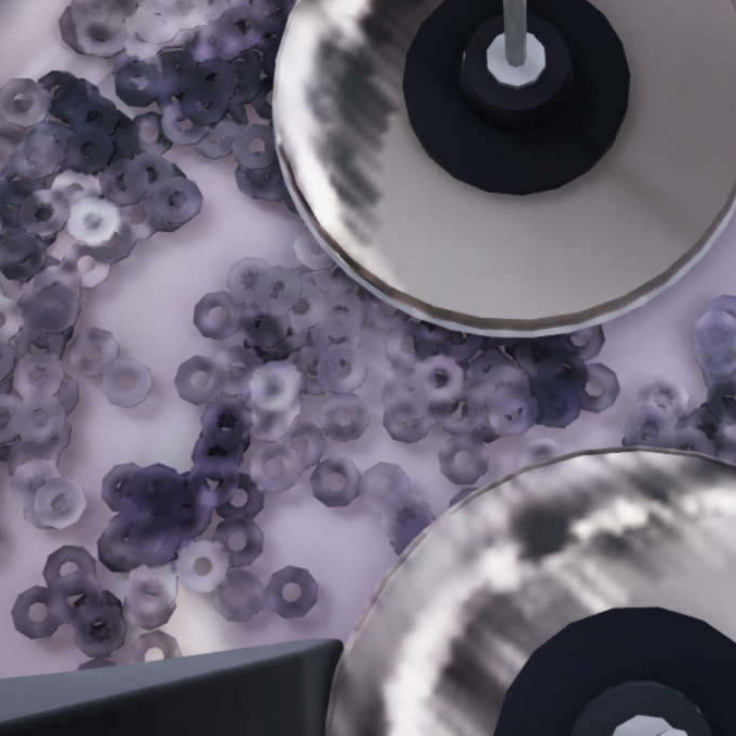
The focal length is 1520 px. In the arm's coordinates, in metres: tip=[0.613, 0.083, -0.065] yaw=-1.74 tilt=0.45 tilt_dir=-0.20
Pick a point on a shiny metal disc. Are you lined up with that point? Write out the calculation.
Shiny metal disc: pixel (434, 138)
Where the gripper would land: (620, 728)
Offset right in the picture ≈ -0.014 m
Offset up in the picture ≈ 0.045 m
Picture right, in the arm's axes = (cos(yaw), sin(yaw)) = (cos(-1.74), sin(-1.74)) = (-0.168, -0.986)
Picture up, in the arm's axes = (-sin(yaw), cos(yaw)) = (0.986, -0.168)
Move = offset right · picture right + offset up · picture up = -0.014 · (-0.168, -0.986) + 0.045 · (0.986, -0.168) = (0.047, 0.006) m
Goal = tip + move = (0.613, 0.083) + (0.047, 0.006) = (0.660, 0.089) m
Length of the move = √(0.047² + 0.006²) = 0.047 m
Lined up (within 0.02 m)? 0.047 ≥ 0.02, so no
